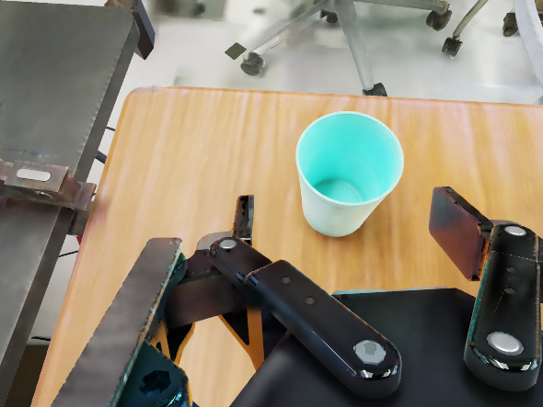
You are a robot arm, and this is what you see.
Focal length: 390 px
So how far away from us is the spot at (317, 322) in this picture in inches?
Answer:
3.2
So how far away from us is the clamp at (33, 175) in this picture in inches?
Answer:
8.4
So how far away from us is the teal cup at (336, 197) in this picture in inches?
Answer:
9.4
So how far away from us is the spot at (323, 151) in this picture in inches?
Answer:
8.4
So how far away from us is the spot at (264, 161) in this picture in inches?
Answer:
10.0
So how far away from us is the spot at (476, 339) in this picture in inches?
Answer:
3.0
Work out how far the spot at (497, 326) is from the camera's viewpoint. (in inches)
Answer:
3.1
